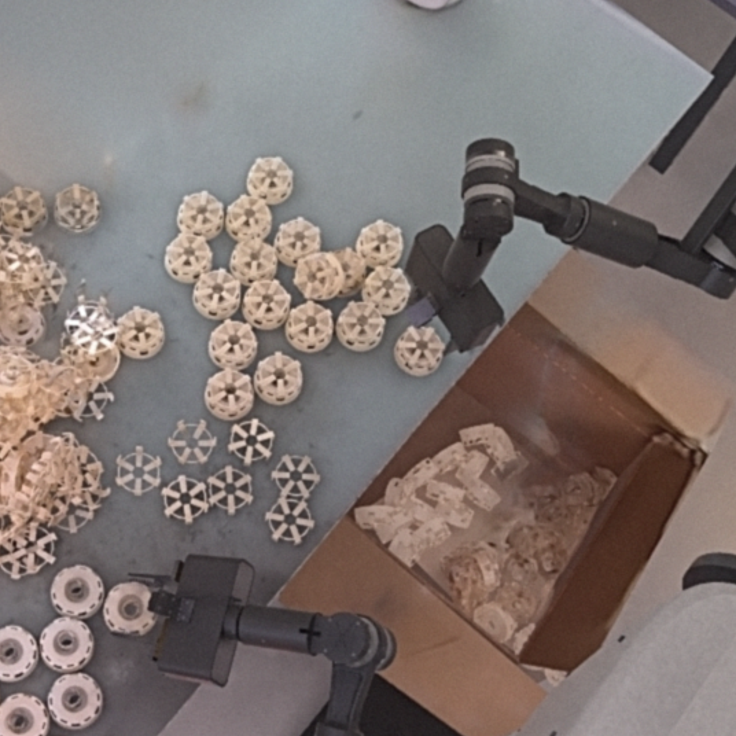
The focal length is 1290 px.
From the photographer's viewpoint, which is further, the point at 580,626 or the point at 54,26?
the point at 580,626

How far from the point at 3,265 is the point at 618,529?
1065 mm

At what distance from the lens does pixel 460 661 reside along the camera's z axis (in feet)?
6.670

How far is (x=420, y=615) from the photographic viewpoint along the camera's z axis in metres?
2.049

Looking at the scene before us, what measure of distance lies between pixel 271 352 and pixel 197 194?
25.4cm

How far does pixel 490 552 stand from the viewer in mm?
2226

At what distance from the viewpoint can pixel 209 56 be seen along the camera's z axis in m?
1.951

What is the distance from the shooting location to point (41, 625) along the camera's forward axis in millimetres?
1587

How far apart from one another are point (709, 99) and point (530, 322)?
2.245 ft

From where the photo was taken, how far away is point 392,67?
6.548ft

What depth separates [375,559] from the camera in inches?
81.45

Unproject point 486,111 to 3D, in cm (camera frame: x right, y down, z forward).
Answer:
(18.1, -39.2, 199.2)

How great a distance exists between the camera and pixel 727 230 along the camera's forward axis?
62.04 inches

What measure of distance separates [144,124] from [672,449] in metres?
1.017

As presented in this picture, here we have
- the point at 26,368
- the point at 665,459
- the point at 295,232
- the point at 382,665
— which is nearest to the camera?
the point at 382,665

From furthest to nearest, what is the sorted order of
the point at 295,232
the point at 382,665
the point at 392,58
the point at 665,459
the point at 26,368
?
the point at 665,459 → the point at 392,58 → the point at 295,232 → the point at 26,368 → the point at 382,665

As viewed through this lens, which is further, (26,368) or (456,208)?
(456,208)

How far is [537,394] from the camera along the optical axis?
7.739 ft

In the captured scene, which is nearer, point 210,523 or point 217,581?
point 217,581

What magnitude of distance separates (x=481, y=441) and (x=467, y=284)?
0.886 metres

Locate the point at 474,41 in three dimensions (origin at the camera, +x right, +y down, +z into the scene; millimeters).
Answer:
(166, -511, 2039)

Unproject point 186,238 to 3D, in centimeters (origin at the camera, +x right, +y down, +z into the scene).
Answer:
(-25.5, -18.2, 179.3)

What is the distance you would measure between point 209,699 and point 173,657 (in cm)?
80.8
